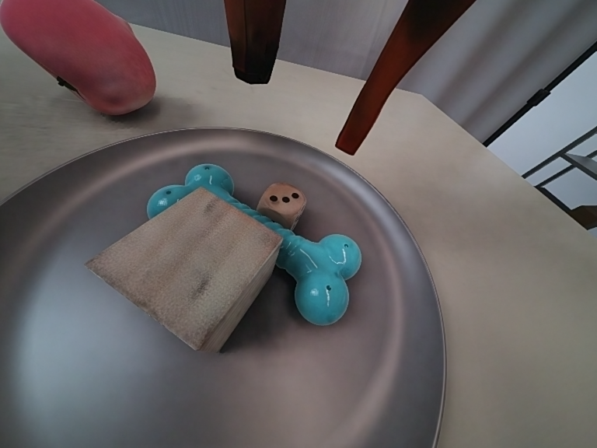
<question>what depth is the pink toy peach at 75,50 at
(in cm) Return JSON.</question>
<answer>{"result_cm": 12.8}</answer>
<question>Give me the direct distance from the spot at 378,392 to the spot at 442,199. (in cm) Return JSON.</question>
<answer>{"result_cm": 22.3}</answer>
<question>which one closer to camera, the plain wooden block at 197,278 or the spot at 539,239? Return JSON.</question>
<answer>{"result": "plain wooden block at 197,278"}</answer>
